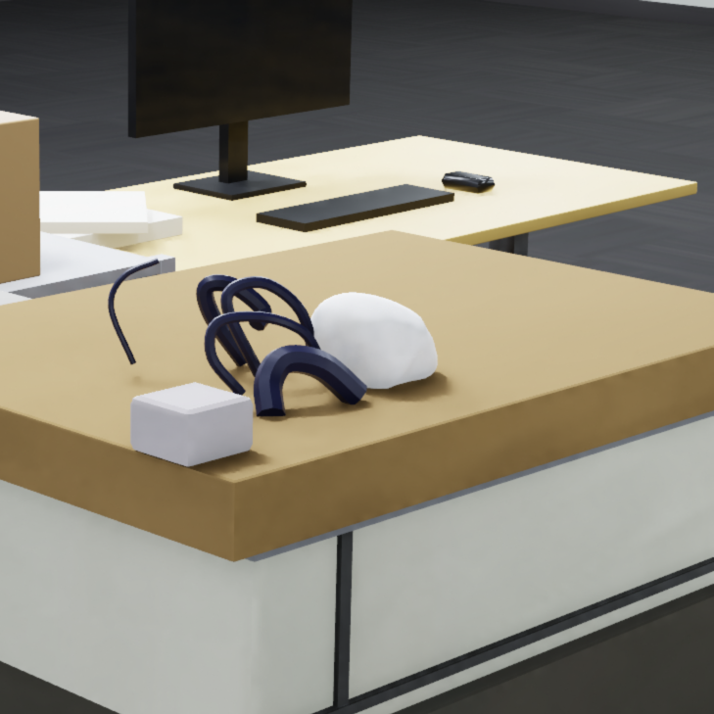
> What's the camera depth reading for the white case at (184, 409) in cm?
100.7
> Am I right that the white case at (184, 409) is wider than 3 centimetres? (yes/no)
yes
